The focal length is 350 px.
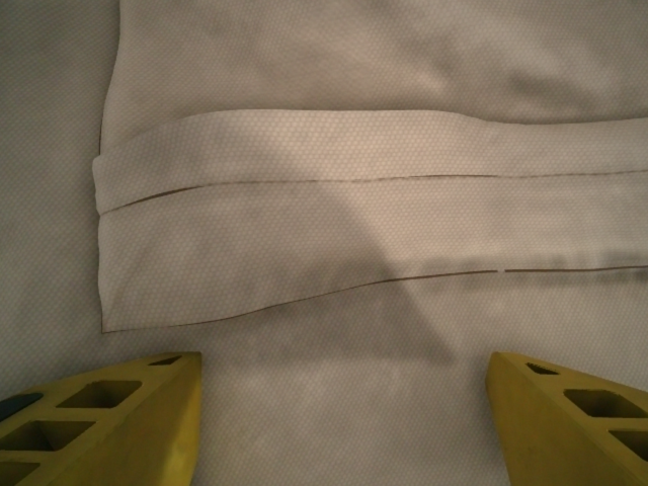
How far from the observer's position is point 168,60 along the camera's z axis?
0.102 meters

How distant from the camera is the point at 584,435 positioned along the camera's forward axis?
0.175 ft

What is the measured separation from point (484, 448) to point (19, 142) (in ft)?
0.484

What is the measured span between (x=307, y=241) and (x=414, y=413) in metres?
0.057

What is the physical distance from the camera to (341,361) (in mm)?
94

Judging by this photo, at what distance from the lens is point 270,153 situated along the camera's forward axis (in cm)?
7.8

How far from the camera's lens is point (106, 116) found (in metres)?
0.096

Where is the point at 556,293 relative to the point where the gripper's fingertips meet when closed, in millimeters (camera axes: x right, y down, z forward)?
(63, -18, 6)

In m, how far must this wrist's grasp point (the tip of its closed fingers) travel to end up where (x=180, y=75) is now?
0.094

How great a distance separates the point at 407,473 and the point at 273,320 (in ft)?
0.184

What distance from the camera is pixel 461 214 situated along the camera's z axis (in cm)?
8.9

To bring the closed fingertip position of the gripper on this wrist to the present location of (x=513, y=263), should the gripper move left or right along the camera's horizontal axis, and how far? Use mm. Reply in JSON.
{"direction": "right", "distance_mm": 49}

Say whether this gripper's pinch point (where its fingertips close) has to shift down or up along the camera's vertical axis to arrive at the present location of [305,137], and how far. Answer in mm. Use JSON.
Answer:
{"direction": "up", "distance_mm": 57}

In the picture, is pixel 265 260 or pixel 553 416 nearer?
pixel 553 416

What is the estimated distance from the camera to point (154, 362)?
0.271ft

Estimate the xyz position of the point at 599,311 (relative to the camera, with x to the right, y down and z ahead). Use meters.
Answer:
(0.084, 0.021, 0.100)

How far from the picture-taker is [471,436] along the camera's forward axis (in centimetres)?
9.4

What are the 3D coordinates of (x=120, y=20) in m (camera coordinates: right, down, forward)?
(-0.061, -0.067, 0.109)

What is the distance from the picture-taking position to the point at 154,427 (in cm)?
6.9

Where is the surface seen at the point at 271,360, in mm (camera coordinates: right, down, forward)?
(-13, 30, 90)

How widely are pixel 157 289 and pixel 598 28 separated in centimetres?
13.4

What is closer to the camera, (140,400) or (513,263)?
(140,400)

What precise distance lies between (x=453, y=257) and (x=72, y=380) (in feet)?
0.305

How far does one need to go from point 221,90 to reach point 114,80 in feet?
0.095
